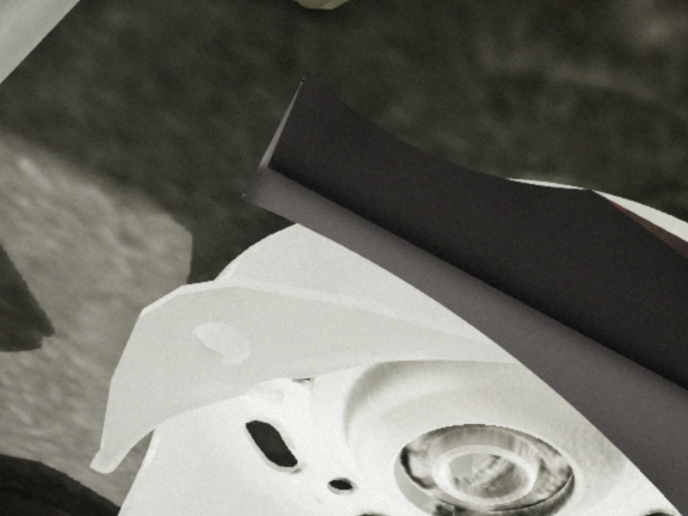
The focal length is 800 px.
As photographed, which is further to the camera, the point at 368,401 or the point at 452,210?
the point at 368,401

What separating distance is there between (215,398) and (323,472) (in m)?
0.05

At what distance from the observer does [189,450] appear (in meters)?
0.10

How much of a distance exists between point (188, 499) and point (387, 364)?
34 mm

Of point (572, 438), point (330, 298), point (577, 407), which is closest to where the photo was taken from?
point (577, 407)

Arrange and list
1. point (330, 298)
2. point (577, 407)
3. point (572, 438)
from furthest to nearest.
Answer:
1. point (572, 438)
2. point (330, 298)
3. point (577, 407)

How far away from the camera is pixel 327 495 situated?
0.12 metres

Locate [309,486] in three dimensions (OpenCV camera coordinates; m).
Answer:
(-0.005, 0.033, 0.114)

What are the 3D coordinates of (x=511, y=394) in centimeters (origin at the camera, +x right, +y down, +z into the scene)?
(1.8, 1.5, 8.4)

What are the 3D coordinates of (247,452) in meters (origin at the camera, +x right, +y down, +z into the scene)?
(-0.013, 0.027, 0.111)

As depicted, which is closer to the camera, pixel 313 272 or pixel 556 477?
pixel 313 272

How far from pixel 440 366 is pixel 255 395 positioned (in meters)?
0.03

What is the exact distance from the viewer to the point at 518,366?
0.09 metres

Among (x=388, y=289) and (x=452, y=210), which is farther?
(x=388, y=289)

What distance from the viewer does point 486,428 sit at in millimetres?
90

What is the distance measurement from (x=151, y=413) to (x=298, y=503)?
0.194 feet

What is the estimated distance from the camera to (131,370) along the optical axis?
61 mm

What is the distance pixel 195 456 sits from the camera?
4.16 inches

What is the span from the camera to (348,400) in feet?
0.32

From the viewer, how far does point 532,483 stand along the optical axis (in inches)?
3.65

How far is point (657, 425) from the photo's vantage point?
0.70 inches
